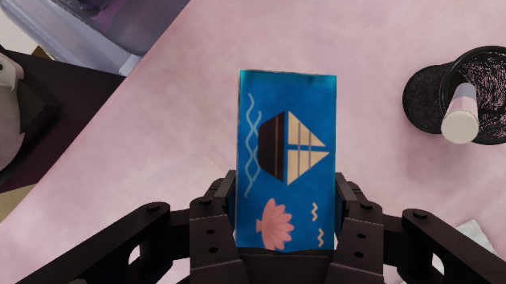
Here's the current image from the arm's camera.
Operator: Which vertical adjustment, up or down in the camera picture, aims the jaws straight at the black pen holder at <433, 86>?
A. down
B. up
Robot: B
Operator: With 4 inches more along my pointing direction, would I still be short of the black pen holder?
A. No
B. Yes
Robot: B
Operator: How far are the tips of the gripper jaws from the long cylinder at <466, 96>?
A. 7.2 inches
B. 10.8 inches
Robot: A
